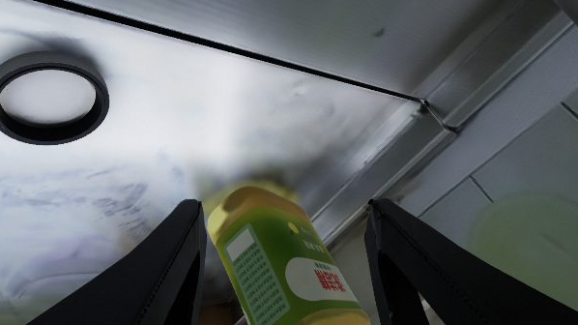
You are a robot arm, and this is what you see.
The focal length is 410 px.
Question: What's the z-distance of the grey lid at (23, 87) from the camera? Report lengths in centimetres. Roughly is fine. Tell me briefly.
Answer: The depth is 22 cm.

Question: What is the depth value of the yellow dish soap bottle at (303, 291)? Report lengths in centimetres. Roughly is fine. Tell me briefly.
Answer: 35 cm from the camera.

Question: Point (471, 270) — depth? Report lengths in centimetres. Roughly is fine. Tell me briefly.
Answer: It's 7 cm away.

